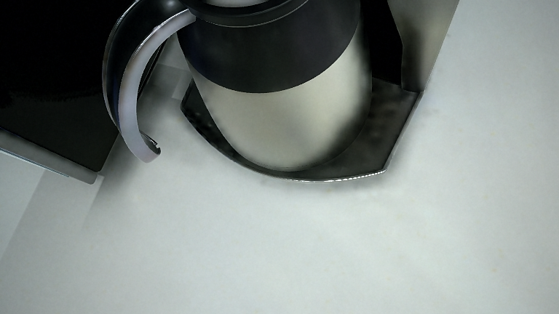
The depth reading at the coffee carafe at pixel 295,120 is 278 millimetres.
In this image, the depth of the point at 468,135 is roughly 366 millimetres.
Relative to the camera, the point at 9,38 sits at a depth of 263 millimetres.
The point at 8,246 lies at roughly 402 millimetres from the camera.
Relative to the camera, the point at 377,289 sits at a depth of 340 millimetres.
